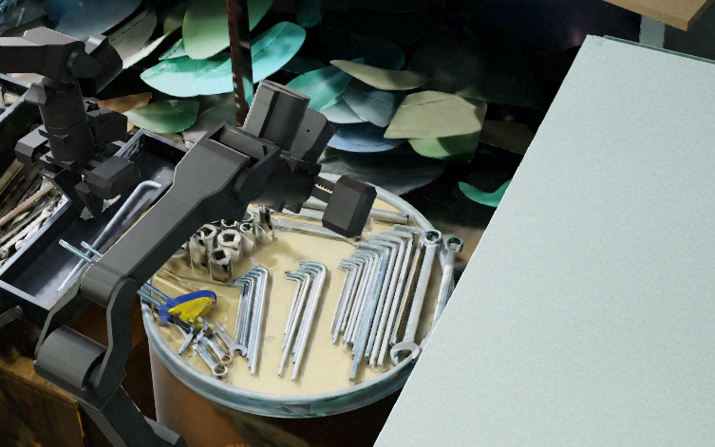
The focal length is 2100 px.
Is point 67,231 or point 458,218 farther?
point 458,218

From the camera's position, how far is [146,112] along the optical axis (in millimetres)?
3175

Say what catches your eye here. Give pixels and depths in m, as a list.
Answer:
- socket (219, 254): 2.681 m
- green rounded plate (159, 113): 3.177 m
- silver ring spanners (456, 250): 2.704 m
- round tool platform (281, 400): 2.536 m

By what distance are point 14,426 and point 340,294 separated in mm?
559

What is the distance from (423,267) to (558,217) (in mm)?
610

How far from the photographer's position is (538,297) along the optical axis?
2013 mm

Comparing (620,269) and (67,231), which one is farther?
(67,231)

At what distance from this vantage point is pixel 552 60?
3121 millimetres

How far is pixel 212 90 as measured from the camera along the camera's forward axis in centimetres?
301.5

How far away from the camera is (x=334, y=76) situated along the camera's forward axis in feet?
10.085

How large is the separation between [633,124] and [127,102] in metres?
1.198

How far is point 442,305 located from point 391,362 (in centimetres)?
10.7

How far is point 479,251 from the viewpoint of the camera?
6.754 ft

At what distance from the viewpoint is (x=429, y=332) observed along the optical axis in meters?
2.615

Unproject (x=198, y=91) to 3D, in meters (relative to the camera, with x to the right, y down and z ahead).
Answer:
(-0.228, -0.190, 3.023)

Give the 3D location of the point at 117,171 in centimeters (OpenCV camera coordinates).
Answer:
(-30.8, -6.7, 269.0)

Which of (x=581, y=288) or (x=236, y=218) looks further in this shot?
(x=236, y=218)

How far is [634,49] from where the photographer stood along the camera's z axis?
89.52 inches
